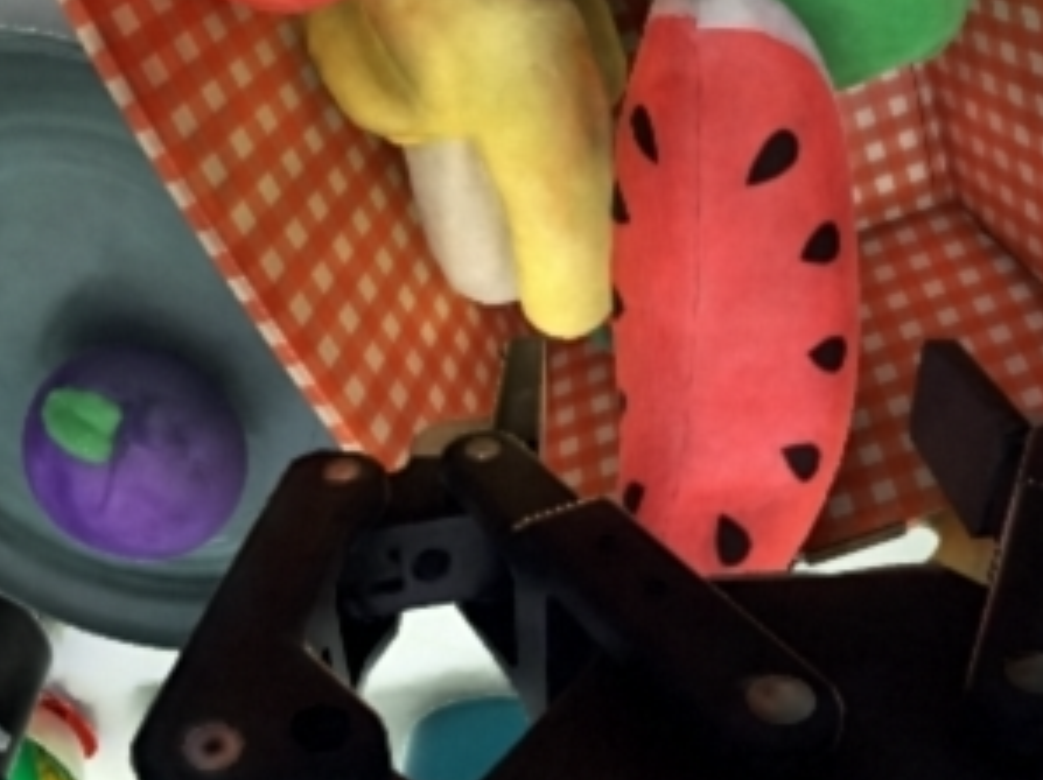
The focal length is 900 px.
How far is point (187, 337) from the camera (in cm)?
27.7
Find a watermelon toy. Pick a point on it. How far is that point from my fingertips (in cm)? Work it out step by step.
Where the fingertips would meet: at (729, 366), depth: about 17.1 cm
Watermelon toy: at (705, 257), depth: about 16.1 cm
Ahead = object depth - fingertip depth = 16.1 - 17.1 = -1.0 cm
Right of the fingertips: about -0.6 cm
Down from the fingertips: about -2.1 cm
Straight-line distance = sqrt(ahead^2 + right^2 + down^2) = sqrt((-1.0)^2 + (-0.6)^2 + (-2.1)^2) = 2.4 cm
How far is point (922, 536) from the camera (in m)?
0.330
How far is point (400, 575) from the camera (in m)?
0.114
